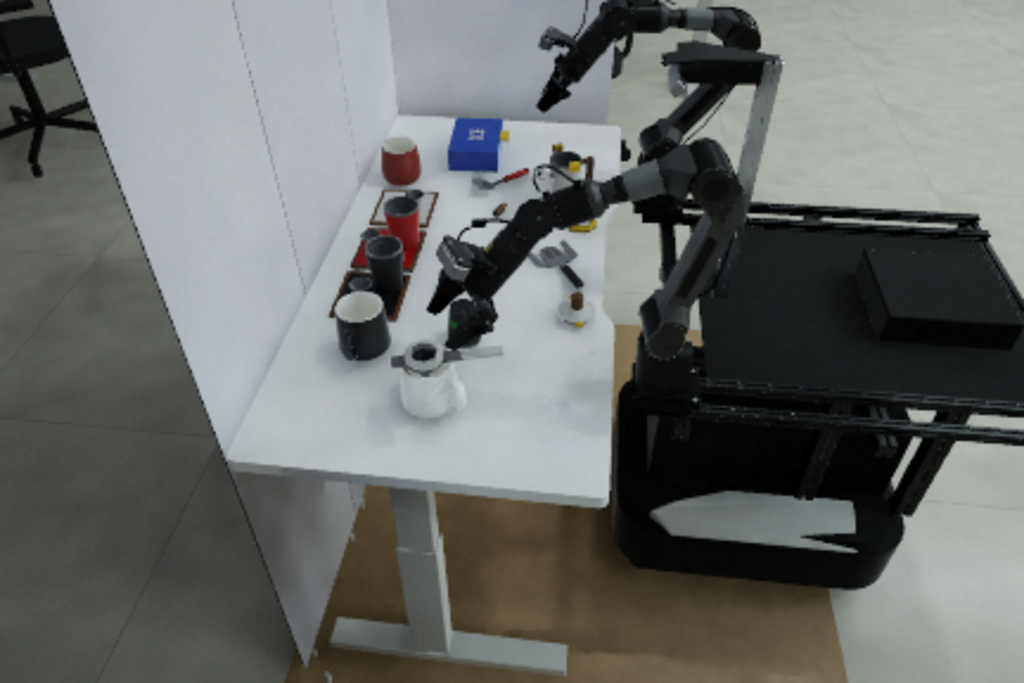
**Question:** How far away does the hawthorne strainer at (551, 252) sit from the point where this was shot?
**Answer:** 5 feet.

**Question:** check: width of the ice chest at (477, 143) < 0.3 feet? Answer yes or no.
**Answer:** No.

